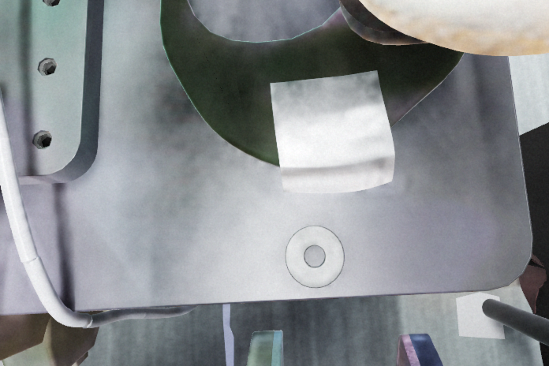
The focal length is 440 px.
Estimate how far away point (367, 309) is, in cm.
95.0
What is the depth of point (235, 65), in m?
0.155
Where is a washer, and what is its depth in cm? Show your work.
Position in the image: (315, 281)
Edge pixels: (314, 225), (314, 287)
Span in pixels = 287 - 225 = 62 px
Real span ≈ 2.0 cm
Distance = focal length · real span / span in pixels = 440 · 2.0 / 62 = 14.2 cm
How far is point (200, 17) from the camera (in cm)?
16.6
